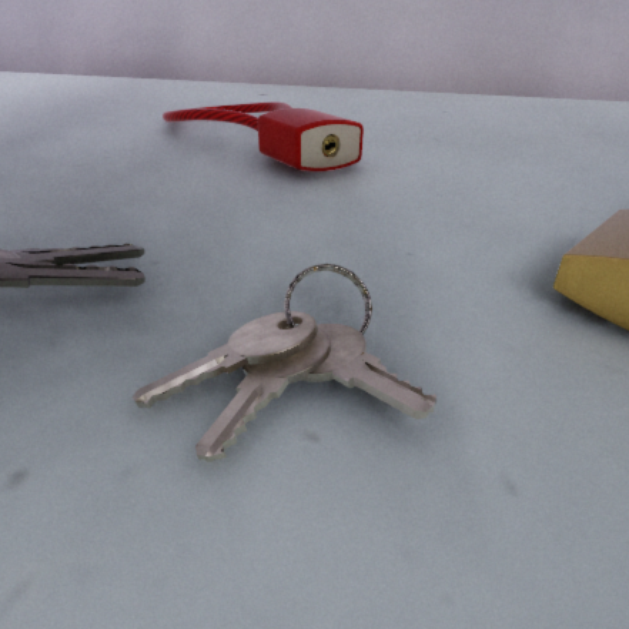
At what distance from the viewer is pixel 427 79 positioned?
0.487m

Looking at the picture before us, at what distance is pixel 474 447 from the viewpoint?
0.220 ft

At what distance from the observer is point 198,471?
64 millimetres

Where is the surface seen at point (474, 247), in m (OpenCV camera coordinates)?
(0.047, -0.019, 0.132)

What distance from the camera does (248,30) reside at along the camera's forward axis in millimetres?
468

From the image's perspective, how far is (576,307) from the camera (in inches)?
4.05

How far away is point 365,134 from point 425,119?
8.0cm

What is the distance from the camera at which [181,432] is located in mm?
71

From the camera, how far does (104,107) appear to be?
31.5 centimetres

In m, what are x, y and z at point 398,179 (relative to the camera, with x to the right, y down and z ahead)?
(0.037, -0.054, 0.192)

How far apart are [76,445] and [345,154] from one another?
161mm

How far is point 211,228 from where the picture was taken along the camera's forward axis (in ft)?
0.461

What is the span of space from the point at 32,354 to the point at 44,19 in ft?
1.651

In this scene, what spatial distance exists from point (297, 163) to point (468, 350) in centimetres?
12.2
